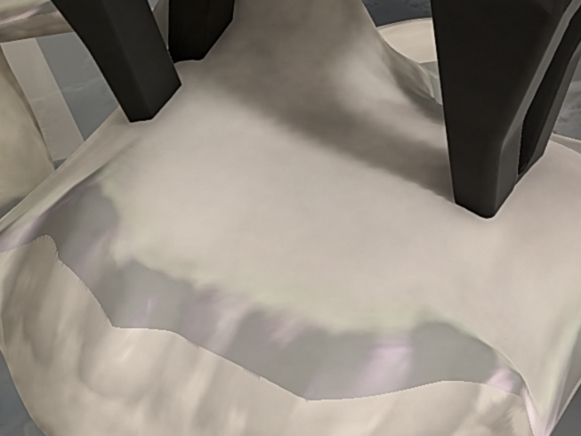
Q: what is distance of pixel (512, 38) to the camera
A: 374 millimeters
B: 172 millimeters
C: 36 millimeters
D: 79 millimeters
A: A
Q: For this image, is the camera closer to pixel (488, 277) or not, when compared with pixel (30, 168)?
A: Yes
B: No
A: A
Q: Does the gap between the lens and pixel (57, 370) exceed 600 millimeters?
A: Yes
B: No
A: B
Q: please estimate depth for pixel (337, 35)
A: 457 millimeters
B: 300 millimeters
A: A
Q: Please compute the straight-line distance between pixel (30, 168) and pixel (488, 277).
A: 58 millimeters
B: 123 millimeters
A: B
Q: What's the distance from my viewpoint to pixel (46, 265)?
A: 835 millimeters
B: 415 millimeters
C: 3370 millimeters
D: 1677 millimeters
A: B
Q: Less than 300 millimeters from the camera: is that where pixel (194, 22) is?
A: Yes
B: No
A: B
